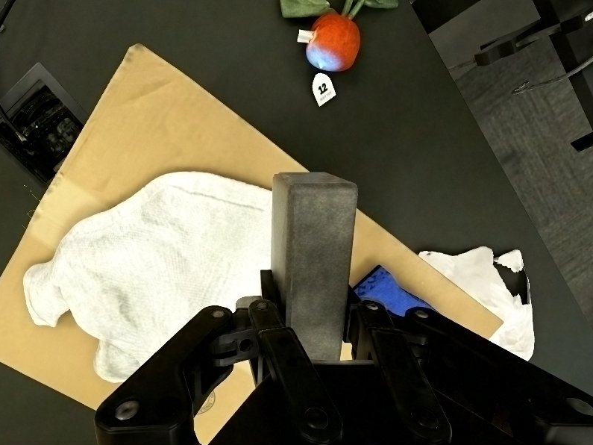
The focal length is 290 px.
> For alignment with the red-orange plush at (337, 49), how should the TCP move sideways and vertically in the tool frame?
101 mm to the right and 213 mm up, roughly.
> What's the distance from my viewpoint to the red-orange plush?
Around 428 mm.
